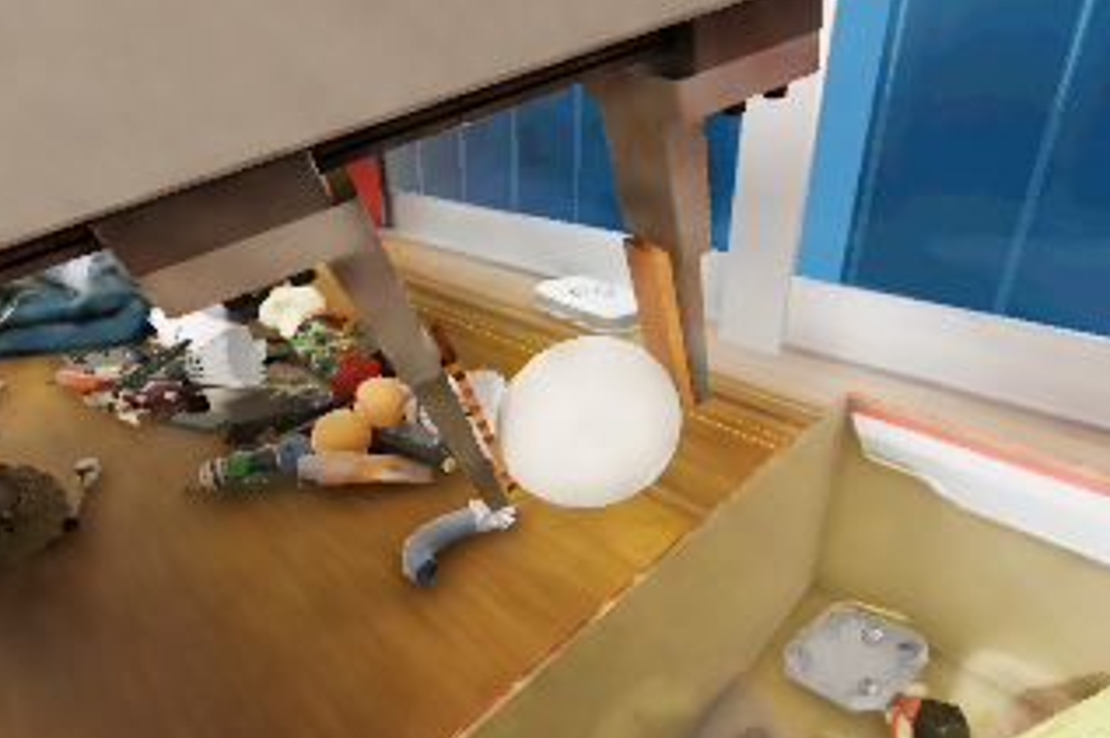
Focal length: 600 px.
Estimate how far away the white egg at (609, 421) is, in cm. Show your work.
Actual span ~ 3.8 cm
Endpoints: (493, 421), (679, 421)
Apparent span = 679 - 493 = 186 px
Depth = focal length * actual span / apparent span = 600 * 3.8 / 186 = 12.3 cm
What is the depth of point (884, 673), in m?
0.257
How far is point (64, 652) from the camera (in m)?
0.273
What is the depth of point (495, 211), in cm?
62.6
